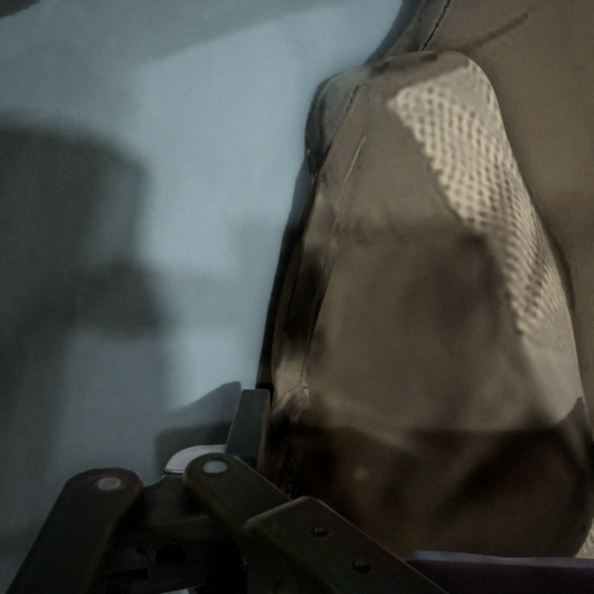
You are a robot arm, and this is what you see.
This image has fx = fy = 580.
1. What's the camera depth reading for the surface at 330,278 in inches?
~6 inches
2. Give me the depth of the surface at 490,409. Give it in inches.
~6 inches
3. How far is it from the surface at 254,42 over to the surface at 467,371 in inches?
~4 inches
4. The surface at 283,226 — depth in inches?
~6 inches
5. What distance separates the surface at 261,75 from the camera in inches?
~6 inches
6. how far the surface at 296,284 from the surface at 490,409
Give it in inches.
~2 inches
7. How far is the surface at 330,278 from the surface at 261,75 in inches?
~2 inches
